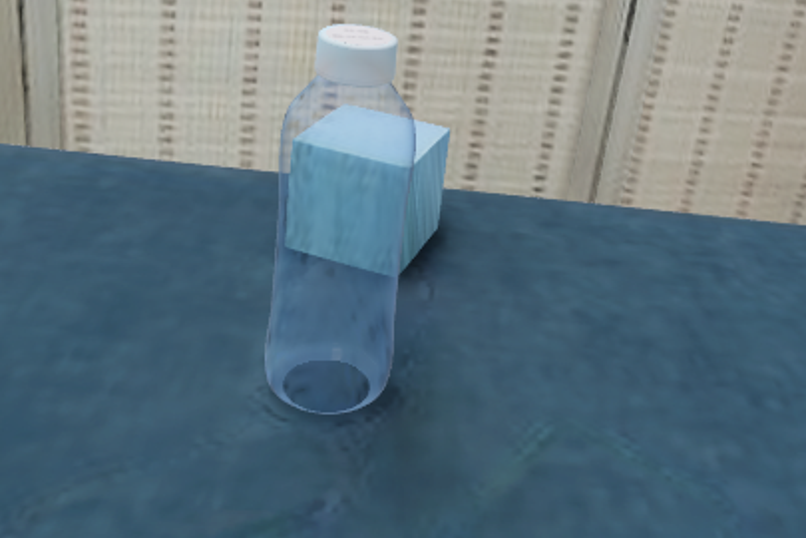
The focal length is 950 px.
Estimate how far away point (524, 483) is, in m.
0.40
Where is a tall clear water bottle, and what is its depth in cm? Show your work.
Location: (333, 363)
Endpoints: (276, 241), (401, 251)
Size in the image = √((401 − 276)² + (251 − 241)²) = 125 px
Physical size ≈ 5.2 cm
Distance = focal length × physical size ÷ size in the image = 950 × 5.2 ÷ 125 = 39.5 cm
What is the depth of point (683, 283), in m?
0.57
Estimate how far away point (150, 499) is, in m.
0.36
